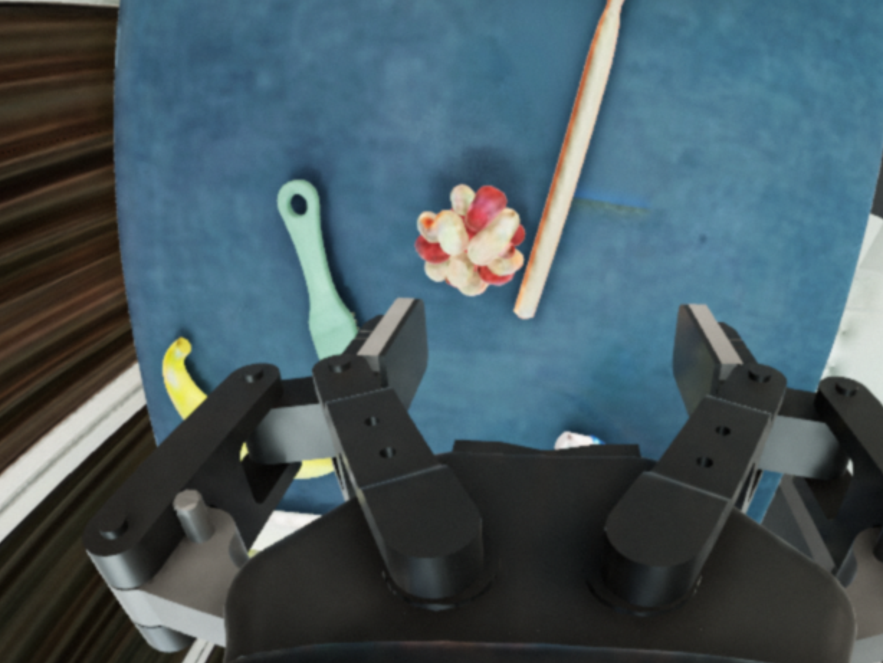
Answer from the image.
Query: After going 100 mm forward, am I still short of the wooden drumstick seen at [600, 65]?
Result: Yes
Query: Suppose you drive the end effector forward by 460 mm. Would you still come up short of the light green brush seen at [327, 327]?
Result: No
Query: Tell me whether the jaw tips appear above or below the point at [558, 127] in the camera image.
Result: Below
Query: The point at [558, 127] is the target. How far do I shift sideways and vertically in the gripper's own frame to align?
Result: 3 mm to the right / 40 mm up
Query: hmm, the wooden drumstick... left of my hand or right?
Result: Right
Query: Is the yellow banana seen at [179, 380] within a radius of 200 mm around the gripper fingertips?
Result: No
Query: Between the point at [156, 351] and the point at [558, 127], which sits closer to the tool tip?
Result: The point at [558, 127]
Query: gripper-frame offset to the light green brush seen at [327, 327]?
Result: 162 mm to the left / 96 mm down / 200 mm forward
